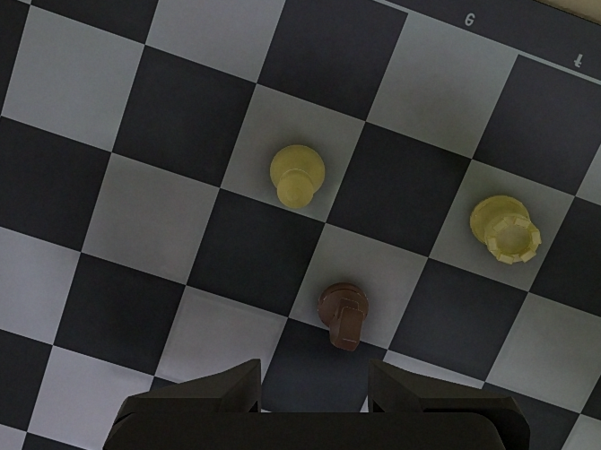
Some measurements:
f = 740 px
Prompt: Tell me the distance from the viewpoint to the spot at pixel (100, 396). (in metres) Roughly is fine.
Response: 0.27 metres.

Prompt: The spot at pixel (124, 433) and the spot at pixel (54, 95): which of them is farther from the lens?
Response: The spot at pixel (54, 95).

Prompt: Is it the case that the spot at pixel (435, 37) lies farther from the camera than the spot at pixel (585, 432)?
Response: No.

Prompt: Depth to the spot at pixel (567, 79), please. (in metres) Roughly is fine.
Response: 0.23 metres.

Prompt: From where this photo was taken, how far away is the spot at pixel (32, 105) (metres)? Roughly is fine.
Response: 0.24 metres.

